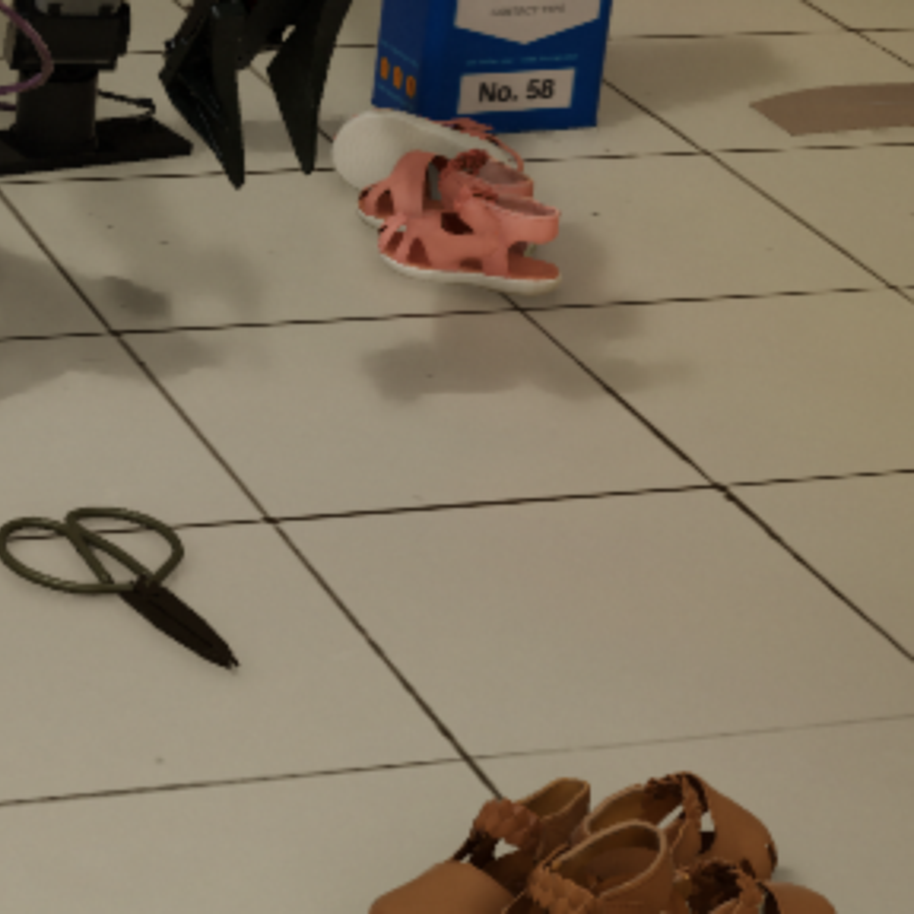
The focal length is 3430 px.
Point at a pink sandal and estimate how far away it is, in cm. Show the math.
Pixel: (522, 220)
Endpoints: (381, 223), (529, 245)
Span in pixels = sqrt((529 - 381)**2 + (245 - 223)**2) = 150 px
Physical span ~ 10.9 cm
Distance from the camera = focal length * physical span / span in pixels = 3430 * 10.9 / 150 = 249.2 cm
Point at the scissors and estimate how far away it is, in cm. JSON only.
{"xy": [211, 645], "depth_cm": 190.2}
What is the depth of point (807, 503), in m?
2.16
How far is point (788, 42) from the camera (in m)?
3.09
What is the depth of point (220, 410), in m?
2.23
